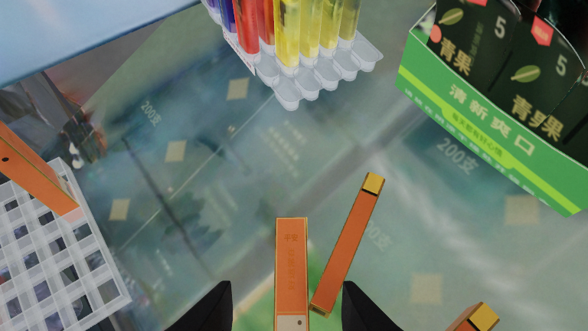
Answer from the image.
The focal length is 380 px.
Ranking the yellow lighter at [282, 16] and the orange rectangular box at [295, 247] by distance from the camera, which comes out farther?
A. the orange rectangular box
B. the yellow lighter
B
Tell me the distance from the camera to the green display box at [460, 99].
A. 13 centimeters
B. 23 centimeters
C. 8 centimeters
B
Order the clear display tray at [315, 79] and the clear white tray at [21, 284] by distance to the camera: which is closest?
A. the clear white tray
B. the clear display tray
A
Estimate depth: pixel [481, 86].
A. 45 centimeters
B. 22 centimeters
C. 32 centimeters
B
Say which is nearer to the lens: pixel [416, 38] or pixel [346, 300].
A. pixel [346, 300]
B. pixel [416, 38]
A
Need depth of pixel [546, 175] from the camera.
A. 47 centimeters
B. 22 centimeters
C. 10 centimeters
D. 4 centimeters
B
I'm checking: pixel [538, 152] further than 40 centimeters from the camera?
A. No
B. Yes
A
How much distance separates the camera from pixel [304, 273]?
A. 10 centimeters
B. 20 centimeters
B
